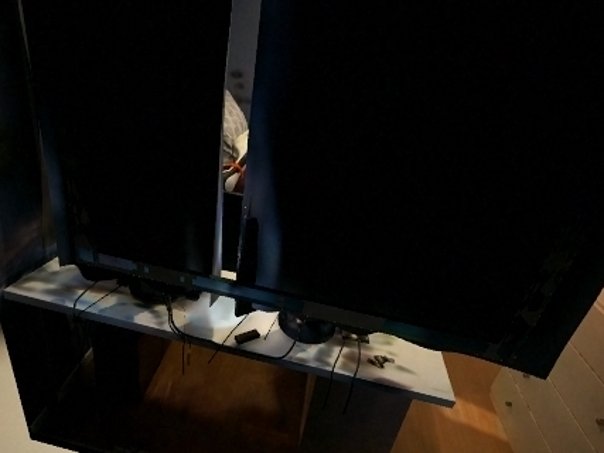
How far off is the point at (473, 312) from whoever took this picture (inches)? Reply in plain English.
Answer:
Roughly 38in from the viewpoint.
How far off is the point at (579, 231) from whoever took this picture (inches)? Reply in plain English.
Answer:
Roughly 31in from the viewpoint.
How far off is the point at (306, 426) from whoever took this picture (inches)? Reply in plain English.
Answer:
Roughly 55in from the viewpoint.
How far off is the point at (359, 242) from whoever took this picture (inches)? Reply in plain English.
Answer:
Roughly 37in from the viewpoint.
